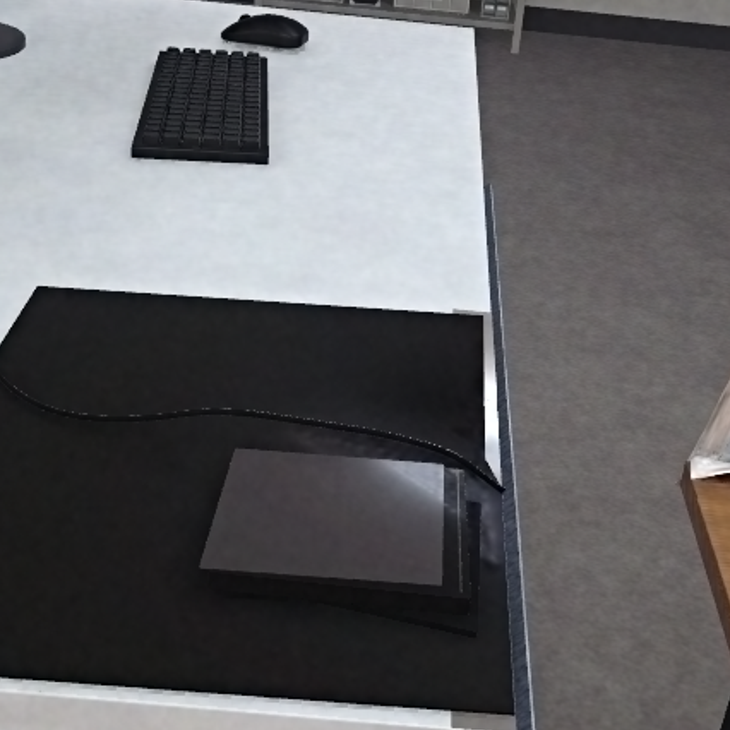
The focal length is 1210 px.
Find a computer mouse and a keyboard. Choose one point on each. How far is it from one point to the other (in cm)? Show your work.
Computer mouse: pixel (268, 24), depth ~ 154.4 cm
Keyboard: pixel (208, 119), depth ~ 121.3 cm
Offset across the image ~ 18.7 cm
Depth offset = 154.4 - 121.3 = 33.1 cm
Distance = sqrt(offset across the image**2 + depth offset**2) = sqrt(18.7**2 + 33.1**2) = 38.0 cm
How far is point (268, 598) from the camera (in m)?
0.600
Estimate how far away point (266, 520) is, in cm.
63.0
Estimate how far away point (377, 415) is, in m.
0.766
